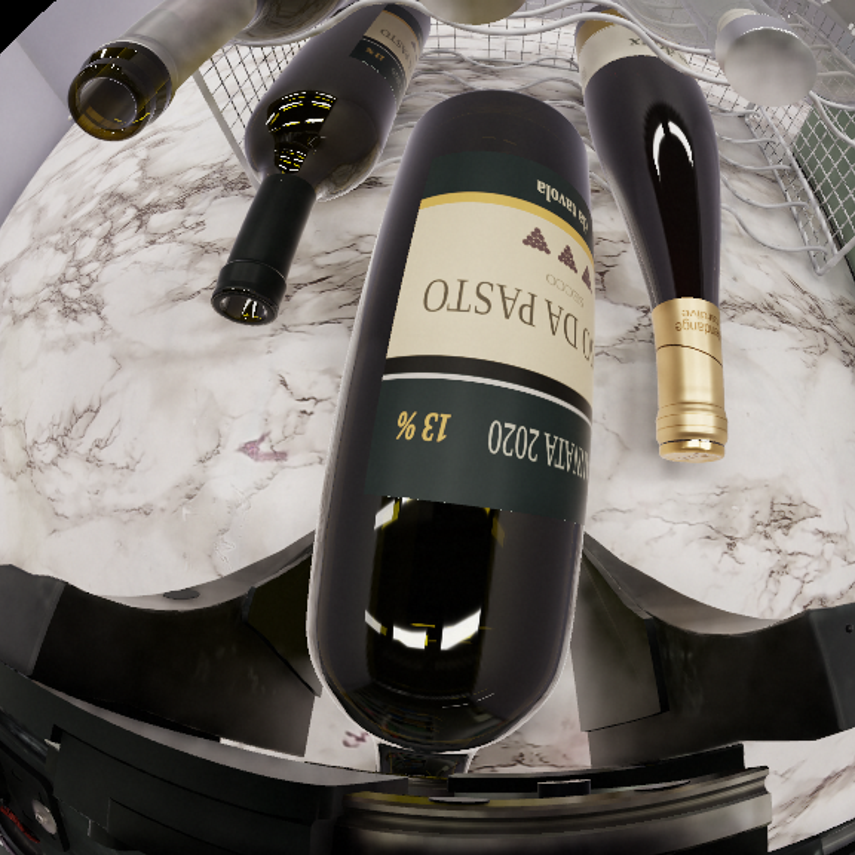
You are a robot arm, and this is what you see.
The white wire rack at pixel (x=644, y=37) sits 21 centimetres from the gripper's fingertips.
